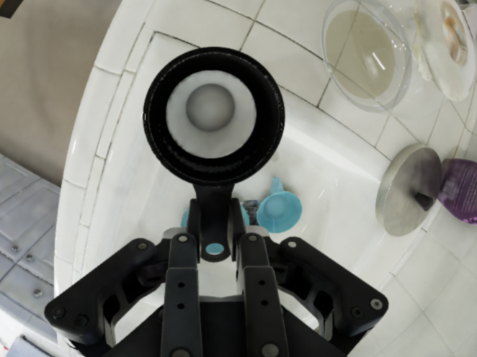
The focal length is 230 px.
In the wrist camera view, aligning the jaws with the blue cup at pixel 272,213 takes a move of 0.15m right and 0.21m down.
To land the fingertips on the clear round container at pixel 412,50, translate the gripper 0.15m right, 0.12m up and 0.01m forward.
The metal lid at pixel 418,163 lies roughly 0.33m from the fingertips.
The picture puts the blue cup at pixel 272,213 at a depth of 0.51m.
